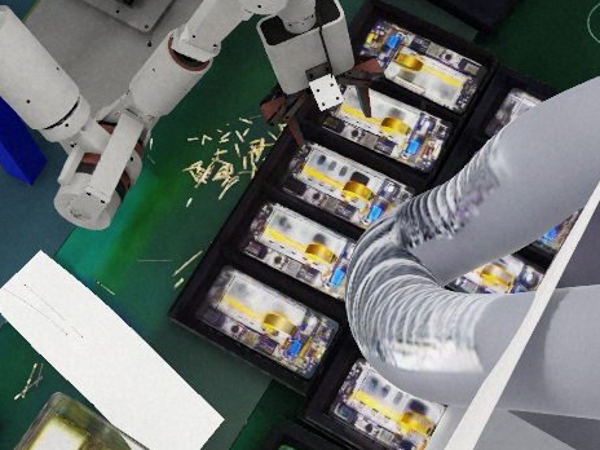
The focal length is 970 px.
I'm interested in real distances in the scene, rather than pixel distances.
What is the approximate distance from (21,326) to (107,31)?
2.211 feet

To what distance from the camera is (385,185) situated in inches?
46.49

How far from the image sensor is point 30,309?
117.5 cm

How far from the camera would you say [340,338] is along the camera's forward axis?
113.1 cm

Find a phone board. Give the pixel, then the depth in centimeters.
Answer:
(238,320), 113.9 centimeters

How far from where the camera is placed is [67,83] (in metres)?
1.013

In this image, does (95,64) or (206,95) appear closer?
(206,95)

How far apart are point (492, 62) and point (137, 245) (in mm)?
498

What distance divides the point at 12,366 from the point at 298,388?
345mm

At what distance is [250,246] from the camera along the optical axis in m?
1.165

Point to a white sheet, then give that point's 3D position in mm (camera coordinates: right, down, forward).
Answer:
(172,406), at (-148, 211, 1124)

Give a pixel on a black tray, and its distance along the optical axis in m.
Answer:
[485,114], 1.166 m

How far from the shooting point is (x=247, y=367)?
3.721ft

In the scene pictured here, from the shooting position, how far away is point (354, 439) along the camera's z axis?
1.050 metres

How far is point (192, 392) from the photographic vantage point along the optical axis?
1128 millimetres

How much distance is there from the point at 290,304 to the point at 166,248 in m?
0.173

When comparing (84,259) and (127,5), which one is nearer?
(84,259)

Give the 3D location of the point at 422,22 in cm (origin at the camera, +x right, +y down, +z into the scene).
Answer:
(15.6, -25.9, 124.0)

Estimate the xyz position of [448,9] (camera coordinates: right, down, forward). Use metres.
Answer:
(0.193, -0.281, 1.264)
